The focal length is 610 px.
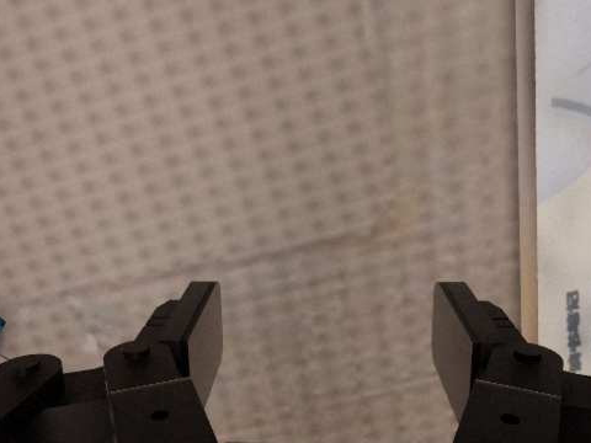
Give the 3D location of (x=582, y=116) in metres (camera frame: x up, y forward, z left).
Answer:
(0.033, 0.192, -0.091)

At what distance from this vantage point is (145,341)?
0.373 feet

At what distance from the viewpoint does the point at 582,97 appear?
0.191m

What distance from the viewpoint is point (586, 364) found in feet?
0.702

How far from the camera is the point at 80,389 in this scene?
0.110 meters

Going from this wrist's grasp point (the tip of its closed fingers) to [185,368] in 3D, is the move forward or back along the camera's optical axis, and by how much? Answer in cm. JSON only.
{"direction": "back", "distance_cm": 3.3}

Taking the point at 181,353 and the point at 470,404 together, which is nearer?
the point at 470,404

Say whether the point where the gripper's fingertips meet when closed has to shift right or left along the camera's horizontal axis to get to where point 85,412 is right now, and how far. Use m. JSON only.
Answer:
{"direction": "left", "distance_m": 0.044}

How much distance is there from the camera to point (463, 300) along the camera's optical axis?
0.451ft

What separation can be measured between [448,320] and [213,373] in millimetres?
57

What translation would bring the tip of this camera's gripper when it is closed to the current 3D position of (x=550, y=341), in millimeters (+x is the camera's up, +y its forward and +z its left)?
(-17, 59, -81)

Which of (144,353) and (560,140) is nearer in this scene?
(144,353)

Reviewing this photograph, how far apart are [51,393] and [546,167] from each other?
16.1cm

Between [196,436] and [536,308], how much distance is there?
16.9 cm

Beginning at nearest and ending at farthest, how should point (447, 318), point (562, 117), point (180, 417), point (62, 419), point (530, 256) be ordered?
point (180, 417) → point (62, 419) → point (447, 318) → point (562, 117) → point (530, 256)

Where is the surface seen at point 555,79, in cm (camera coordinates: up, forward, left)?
(4.4, 19.0, -8.1)

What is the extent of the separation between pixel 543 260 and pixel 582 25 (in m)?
0.075

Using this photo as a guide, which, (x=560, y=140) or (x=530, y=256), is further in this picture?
(x=530, y=256)

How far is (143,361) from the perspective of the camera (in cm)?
10.9

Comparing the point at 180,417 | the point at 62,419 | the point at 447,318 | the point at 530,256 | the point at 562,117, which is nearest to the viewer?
the point at 180,417

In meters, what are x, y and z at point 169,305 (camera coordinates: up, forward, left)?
(-0.020, 0.147, 0.031)

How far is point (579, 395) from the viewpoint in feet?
0.348

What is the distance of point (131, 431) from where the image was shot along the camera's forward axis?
0.080 meters

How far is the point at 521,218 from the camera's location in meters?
0.224

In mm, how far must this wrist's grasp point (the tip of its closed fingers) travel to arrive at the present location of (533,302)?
101
